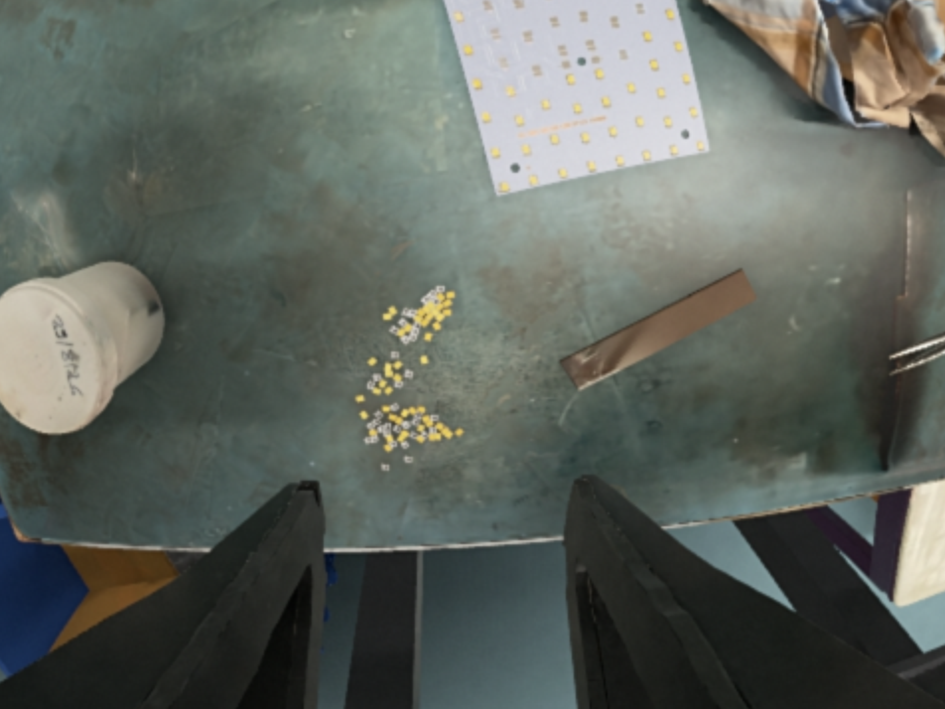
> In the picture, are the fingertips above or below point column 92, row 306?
Below
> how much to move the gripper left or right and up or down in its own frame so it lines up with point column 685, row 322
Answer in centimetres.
Right by 11.3 cm; down by 5.1 cm
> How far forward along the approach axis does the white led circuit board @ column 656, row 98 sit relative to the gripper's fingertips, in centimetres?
19.0 cm
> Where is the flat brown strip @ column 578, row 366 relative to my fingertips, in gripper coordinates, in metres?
Right by 0.062 m; down by 0.072 m; forward by 0.163 m
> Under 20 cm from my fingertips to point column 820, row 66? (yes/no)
No
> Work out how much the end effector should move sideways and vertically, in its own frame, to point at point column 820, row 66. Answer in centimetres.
Right by 16.2 cm; up by 7.5 cm
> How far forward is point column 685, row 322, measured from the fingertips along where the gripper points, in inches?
6.6 in
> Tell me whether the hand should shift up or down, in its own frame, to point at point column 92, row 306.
Down
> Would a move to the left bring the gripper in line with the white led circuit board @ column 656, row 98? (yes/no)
No
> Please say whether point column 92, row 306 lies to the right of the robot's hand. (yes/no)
No
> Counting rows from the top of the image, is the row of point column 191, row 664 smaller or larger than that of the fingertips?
Larger
